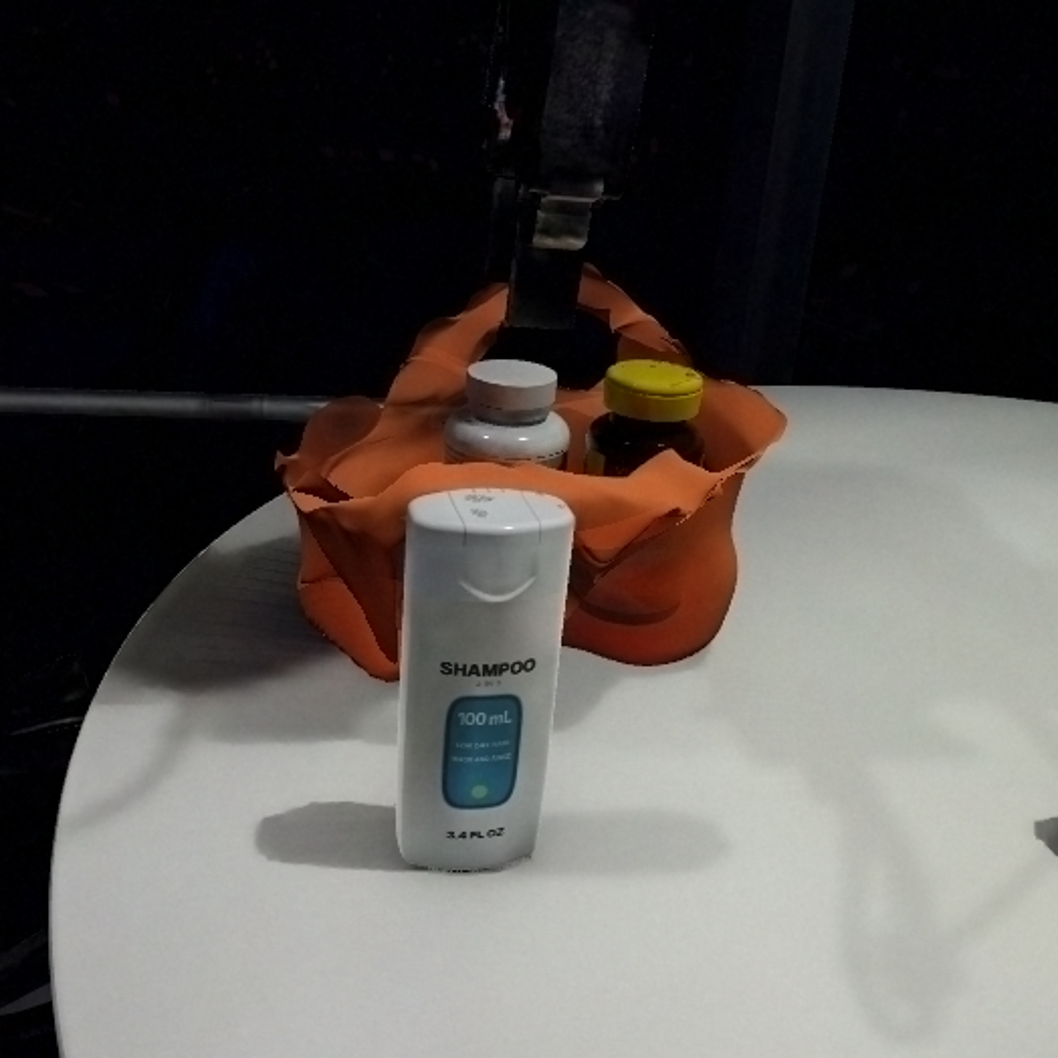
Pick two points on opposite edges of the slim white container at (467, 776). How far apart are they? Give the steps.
Physical span: about 4.6 cm
Edge pixels: (398, 719), (551, 732)
Span in pixels = sqrt((551 - 398)^2 + (732 - 719)^2) = 154 px
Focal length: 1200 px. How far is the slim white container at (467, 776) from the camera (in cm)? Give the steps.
Depth = focal length * physical span / span in pixels = 1200 * 4.6 / 154 = 35.8 cm
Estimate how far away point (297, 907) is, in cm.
35.8
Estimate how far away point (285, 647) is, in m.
0.497
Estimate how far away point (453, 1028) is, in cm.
31.9
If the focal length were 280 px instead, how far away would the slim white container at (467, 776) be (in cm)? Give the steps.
Depth = focal length * physical span / span in pixels = 280 * 4.6 / 154 = 8.4 cm
